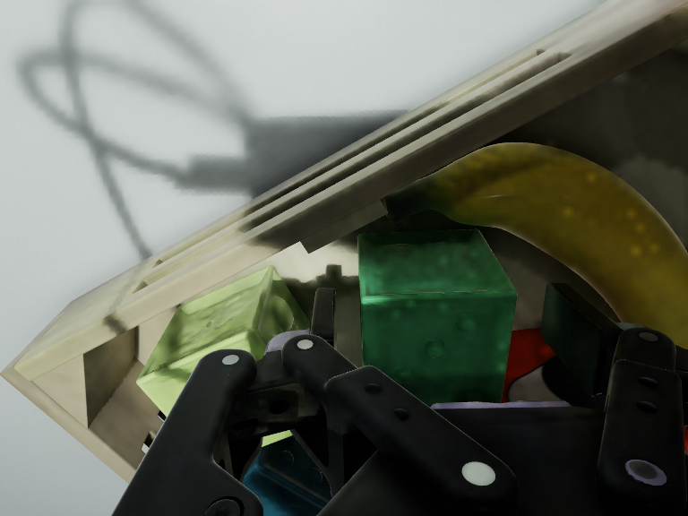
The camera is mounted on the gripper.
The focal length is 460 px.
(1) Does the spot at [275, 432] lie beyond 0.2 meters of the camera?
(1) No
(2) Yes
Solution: 1
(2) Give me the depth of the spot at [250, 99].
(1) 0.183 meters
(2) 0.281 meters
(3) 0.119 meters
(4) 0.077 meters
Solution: 1
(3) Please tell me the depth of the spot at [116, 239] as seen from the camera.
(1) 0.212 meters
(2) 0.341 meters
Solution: 1
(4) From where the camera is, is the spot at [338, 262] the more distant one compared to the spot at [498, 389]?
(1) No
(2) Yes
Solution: 2
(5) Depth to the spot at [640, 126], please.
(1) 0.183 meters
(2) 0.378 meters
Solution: 1
